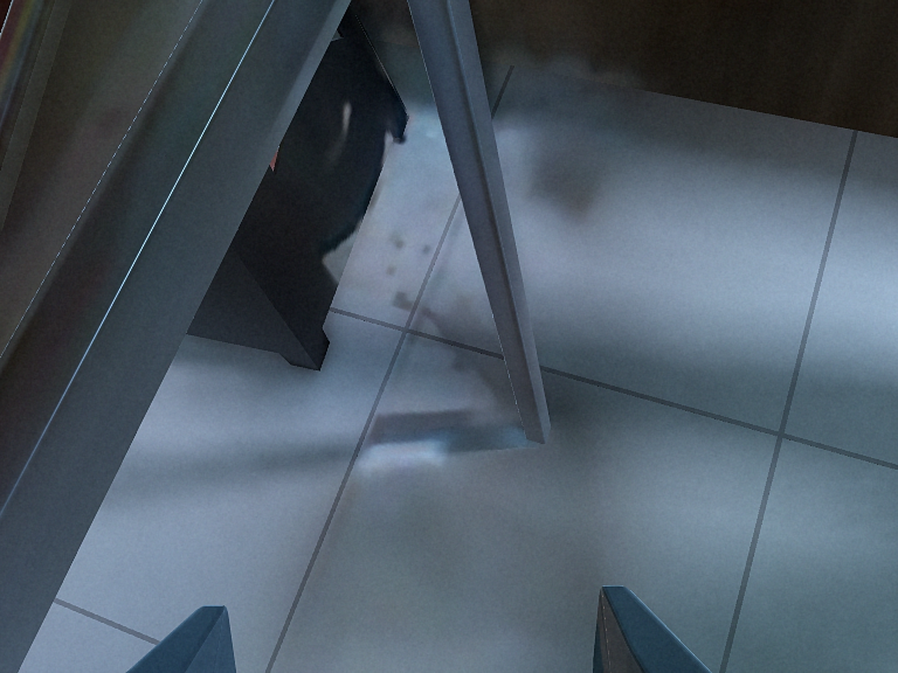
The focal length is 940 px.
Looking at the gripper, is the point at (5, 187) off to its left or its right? left
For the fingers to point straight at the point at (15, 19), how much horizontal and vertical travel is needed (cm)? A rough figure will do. left: 11 cm / up: 4 cm
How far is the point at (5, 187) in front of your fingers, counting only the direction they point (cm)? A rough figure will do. around 17 cm
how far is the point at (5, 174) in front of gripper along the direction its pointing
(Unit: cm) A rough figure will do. around 17 cm
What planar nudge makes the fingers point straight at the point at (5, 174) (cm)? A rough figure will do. left: 12 cm / up: 0 cm
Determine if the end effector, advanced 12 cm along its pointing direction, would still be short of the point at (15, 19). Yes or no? yes
